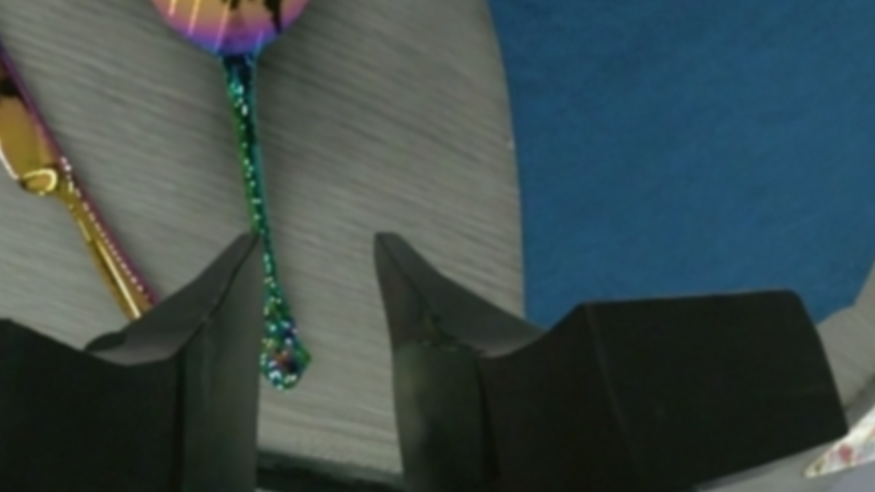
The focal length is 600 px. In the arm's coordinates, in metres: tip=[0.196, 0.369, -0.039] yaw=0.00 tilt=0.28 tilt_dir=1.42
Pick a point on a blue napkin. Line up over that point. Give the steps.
Blue napkin: pixel (696, 147)
Going straight down, the gripper lands at: (313, 161)
Gap right in the image ≈ 0.125 m
Gap up in the image ≈ 0.003 m
Image right, in the arm's axes = (cos(yaw), sin(yaw)) = (cos(0.00), sin(0.00)) = (1.000, 0.000)
Image up, in the arm's axes = (-sin(yaw), cos(yaw)) = (0.000, 1.000)
Move = gap right × image right + gap up × image up = 0.125 × (1.000, 0.000) + 0.003 × (0.000, 1.000) = (0.125, 0.003) m
Goal = tip + move = (0.196, 0.369) + (0.125, 0.003) = (0.321, 0.372) m
Distance to move = √(0.125² + 0.003²) = 0.125 m
Lined up before the move (within 0.02 m)? 0.125 ≥ 0.02, so no
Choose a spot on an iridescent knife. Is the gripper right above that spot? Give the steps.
Iridescent knife: pixel (24, 161)
Going straight down, the gripper lands at: (313, 161)
Gap right in the image ≈ -0.083 m
Gap up in the image ≈ 0.010 m
Image right, in the arm's axes = (cos(yaw), sin(yaw)) = (cos(0.00), sin(0.00)) = (1.000, 0.000)
Image up, in the arm's axes = (-sin(yaw), cos(yaw)) = (0.000, 1.000)
Move = gap right × image right + gap up × image up = -0.083 × (1.000, 0.000) + 0.010 × (0.000, 1.000) = (-0.083, 0.010) m
Goal = tip + move = (0.196, 0.369) + (-0.083, 0.010) = (0.113, 0.379) m
Distance to move = √((-0.083)² + 0.010²) = 0.084 m
Lined up (within 0.02 m)? 0.084 ≥ 0.02, so no
